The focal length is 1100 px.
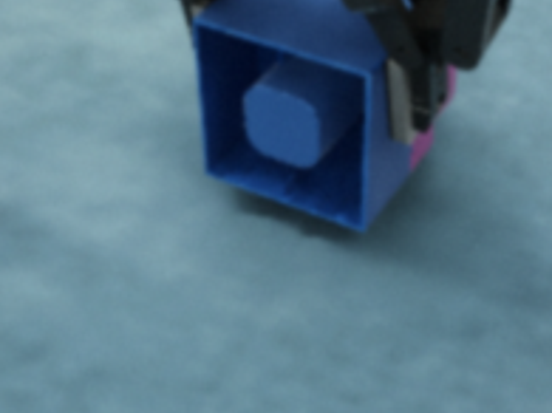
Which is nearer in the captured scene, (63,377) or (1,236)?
(63,377)

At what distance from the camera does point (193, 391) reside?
1.103ft

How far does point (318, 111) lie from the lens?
348 mm

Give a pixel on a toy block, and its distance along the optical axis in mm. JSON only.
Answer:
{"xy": [304, 77], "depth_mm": 356}

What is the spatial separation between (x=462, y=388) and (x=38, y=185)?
172 millimetres

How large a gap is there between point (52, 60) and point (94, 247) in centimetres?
11.2

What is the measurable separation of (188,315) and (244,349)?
0.93 inches

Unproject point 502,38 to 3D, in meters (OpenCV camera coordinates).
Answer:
(0.097, -0.072, 0.464)

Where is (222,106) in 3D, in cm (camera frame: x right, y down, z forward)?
(-1.8, -3.4, 38.3)

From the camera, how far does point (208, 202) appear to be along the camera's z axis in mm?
397

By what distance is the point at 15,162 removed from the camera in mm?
417

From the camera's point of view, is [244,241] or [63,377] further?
[244,241]

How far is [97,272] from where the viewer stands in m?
0.374

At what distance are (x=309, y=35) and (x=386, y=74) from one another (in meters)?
0.027

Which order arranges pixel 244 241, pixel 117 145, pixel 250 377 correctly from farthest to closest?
pixel 117 145 > pixel 244 241 > pixel 250 377

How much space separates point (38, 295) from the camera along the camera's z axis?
14.49 inches

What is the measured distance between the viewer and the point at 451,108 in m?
0.431

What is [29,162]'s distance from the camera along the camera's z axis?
0.417 m
